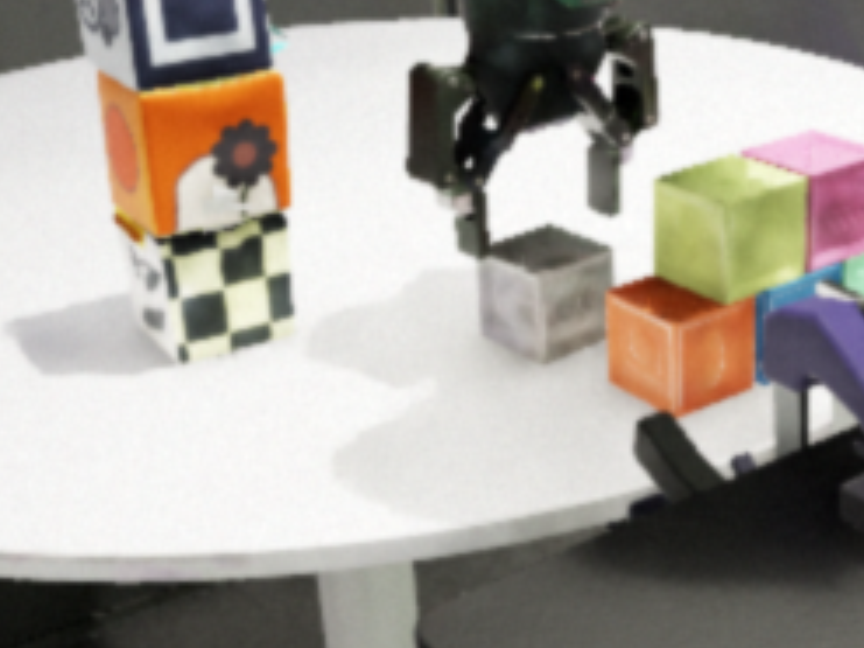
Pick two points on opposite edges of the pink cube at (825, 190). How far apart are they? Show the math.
Physical size ≈ 7.5 cm
Edge pixels: (804, 130), (850, 259)
Apparent size = √((850 − 804)² + (259 − 130)²) = 137 px
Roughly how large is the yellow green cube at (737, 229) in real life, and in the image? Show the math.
Physical size ≈ 7.3 cm
Edge pixels: (654, 229), (803, 229)
Apparent size = 803 − 654 = 149 px
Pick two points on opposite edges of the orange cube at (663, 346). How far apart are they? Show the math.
Physical size ≈ 7.4 cm
Edge pixels: (608, 346), (754, 346)
Apparent size = 754 − 608 = 146 px
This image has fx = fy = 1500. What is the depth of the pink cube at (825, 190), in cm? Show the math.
Distance = focal length × physical size / apparent size = 1500 × 7.5 / 137 = 82.1 cm
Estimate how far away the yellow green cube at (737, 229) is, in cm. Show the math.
Distance = focal length × physical size / apparent size = 1500 × 7.3 / 149 = 73.5 cm
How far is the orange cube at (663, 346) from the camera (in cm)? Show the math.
Distance = focal length × physical size / apparent size = 1500 × 7.4 / 146 = 76.0 cm
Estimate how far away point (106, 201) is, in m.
1.087
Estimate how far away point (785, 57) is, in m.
1.338
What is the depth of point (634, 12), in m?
1.991
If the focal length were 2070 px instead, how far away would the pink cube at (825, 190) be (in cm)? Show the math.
Distance = focal length × physical size / apparent size = 2070 × 7.5 / 137 = 113.3 cm
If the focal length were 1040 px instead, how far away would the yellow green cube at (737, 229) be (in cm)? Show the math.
Distance = focal length × physical size / apparent size = 1040 × 7.3 / 149 = 51.0 cm
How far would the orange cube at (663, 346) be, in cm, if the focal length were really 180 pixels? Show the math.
Distance = focal length × physical size / apparent size = 180 × 7.4 / 146 = 9.1 cm
